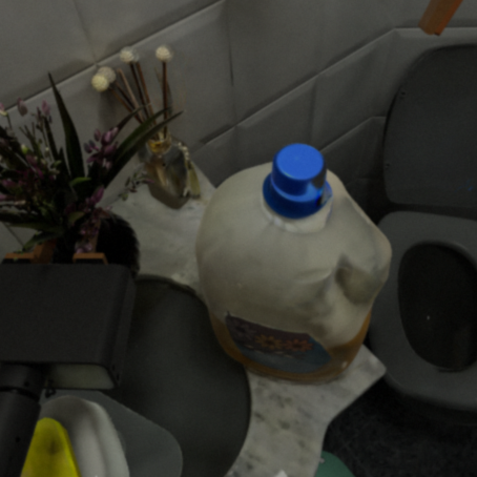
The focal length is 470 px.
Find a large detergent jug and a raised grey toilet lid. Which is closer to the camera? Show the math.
Large detergent jug: at (275, 293), depth ≈ 40.6 cm
Raised grey toilet lid: at (468, 120), depth ≈ 107.8 cm
Depths: 40.6 < 107.8
Closer to the camera: large detergent jug
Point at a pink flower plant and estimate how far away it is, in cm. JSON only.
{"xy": [68, 199], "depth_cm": 40.2}
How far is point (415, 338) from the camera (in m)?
1.26
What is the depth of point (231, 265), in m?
0.41
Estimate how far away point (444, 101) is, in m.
1.06
